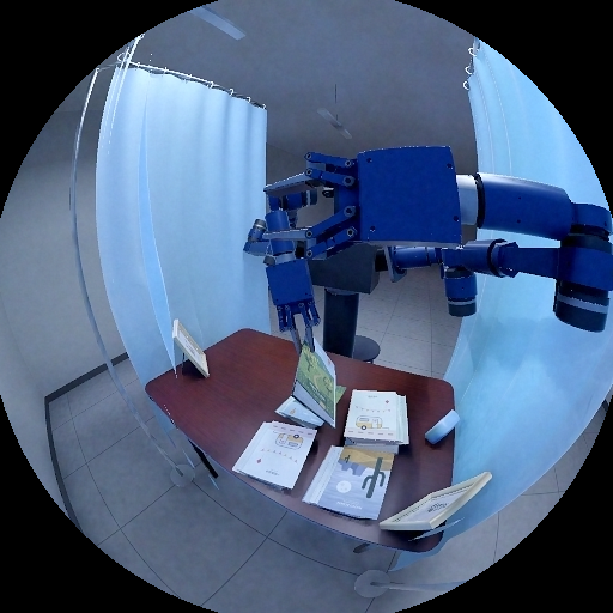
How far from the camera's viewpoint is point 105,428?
101.0cm

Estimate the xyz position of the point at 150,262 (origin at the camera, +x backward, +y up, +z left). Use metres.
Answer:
(-0.272, 0.067, 0.238)

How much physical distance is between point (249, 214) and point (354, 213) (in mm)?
971

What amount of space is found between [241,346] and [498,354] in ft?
3.082

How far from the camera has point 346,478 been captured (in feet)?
1.237

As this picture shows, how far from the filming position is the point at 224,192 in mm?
832

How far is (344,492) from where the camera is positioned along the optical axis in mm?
342

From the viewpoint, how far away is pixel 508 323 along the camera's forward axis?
33.6cm

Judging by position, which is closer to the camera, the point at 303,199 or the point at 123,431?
the point at 303,199

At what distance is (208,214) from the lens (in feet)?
2.616

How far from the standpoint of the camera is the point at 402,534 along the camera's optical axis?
23.9 centimetres

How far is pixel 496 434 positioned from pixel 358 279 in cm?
68.2

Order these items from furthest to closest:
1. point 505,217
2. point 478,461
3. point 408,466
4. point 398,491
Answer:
point 408,466 > point 398,491 > point 478,461 > point 505,217

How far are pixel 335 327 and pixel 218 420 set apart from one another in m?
0.609

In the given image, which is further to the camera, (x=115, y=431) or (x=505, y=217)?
(x=115, y=431)

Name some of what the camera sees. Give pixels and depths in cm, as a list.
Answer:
- light blue cloth [158,296]: 29.8 cm
- green landscape photo album [313,396]: 37.2 cm
- white illustrated photo album [386,425]: 47.2 cm
- painted landscape photo album [362,495]: 32.9 cm

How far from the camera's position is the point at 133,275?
1.813ft

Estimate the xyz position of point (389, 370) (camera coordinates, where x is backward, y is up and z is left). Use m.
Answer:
(-0.779, -0.246, -0.320)
